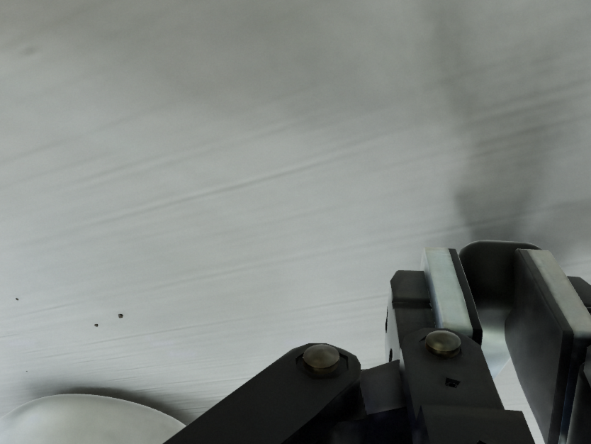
Could you estimate how far the spot at pixel <122, 436> is from the camera, in millimeters? Format: JSON
=> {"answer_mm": 294}
Tell me how far into the scene the spot at pixel <589, 418> sits, measured from the camera. In millimeters, please. Format: JSON
=> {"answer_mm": 126}
Q: distance between the spot at pixel <589, 418> and the spot at pixel <371, 345>, in millimeters? Format: JSON
=> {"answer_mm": 125}
